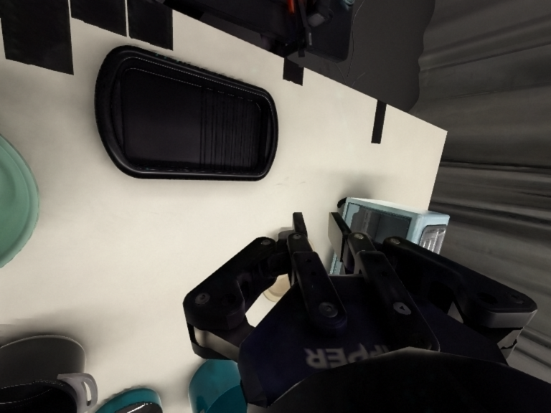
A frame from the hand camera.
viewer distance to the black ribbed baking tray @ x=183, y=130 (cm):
32
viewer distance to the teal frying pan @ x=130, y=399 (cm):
35
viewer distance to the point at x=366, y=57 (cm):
163
